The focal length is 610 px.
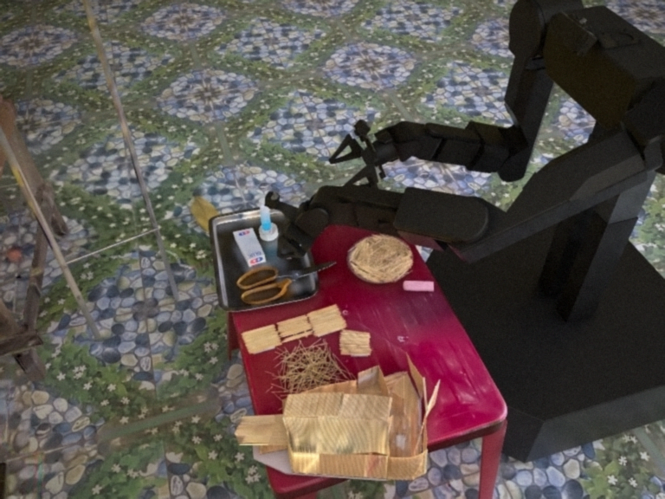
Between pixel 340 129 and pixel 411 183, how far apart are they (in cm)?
46.3

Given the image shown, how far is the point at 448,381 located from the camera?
3.810 feet

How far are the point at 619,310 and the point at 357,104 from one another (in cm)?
157.0

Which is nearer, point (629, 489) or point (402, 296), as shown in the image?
point (402, 296)

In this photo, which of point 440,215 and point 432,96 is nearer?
point 440,215

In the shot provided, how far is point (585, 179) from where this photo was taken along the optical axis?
0.985 meters

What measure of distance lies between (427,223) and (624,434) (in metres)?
0.984

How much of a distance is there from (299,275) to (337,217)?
0.615 ft

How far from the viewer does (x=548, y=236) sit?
180.3 cm

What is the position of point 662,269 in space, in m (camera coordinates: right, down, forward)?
(1.103, 0.068, 2.027)

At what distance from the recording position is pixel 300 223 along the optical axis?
1.252m

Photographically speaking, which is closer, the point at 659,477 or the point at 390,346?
the point at 390,346

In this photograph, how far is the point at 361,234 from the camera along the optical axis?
1450mm

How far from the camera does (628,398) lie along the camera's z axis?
4.715 ft

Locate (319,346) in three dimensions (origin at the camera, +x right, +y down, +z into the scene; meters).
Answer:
(-0.025, 0.196, 1.224)

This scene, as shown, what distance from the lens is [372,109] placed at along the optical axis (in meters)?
2.743

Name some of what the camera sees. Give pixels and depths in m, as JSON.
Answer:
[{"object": "orange handled scissors", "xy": [305, 271], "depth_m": 1.340}, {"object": "tan stick model house", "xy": [320, 427], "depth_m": 0.990}, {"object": "white glue box", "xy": [247, 241], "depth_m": 1.407}, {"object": "stick panel", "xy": [350, 344], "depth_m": 1.222}]

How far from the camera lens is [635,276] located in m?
1.687
